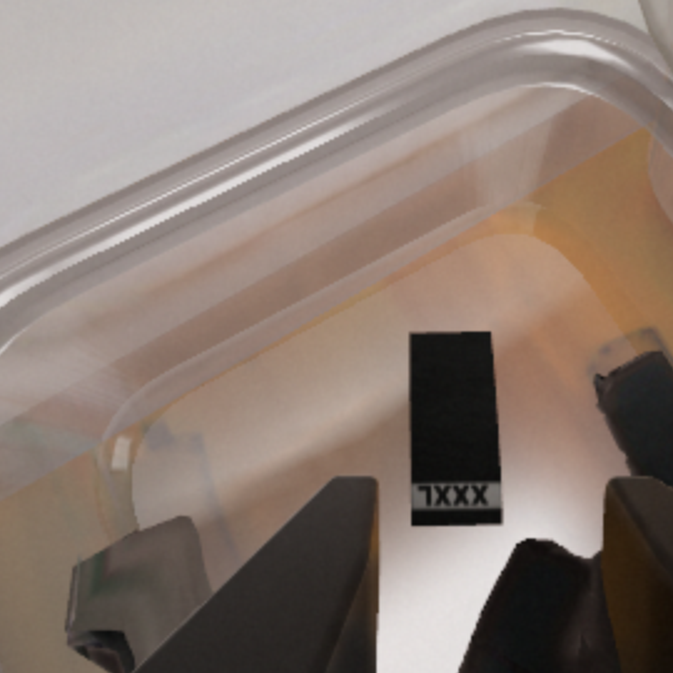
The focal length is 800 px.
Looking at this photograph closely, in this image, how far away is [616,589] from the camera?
7.0cm

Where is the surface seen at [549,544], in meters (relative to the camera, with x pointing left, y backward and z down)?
(-0.033, -0.125, 0.029)

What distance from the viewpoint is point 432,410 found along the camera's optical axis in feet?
0.39

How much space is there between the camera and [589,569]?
124mm

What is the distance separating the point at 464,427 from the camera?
4.58 inches

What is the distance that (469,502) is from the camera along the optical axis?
115 millimetres

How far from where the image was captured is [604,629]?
122 millimetres

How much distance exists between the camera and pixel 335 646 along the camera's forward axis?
0.05 metres

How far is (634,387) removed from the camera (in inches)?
5.01

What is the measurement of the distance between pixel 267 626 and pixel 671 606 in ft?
0.09

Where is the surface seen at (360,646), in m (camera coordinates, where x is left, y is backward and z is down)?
(-0.002, -0.058, 0.019)

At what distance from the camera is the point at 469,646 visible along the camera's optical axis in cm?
12.1

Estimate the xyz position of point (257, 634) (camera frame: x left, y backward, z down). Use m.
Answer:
(0.004, -0.050, 0.016)

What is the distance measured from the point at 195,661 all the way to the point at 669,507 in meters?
0.04
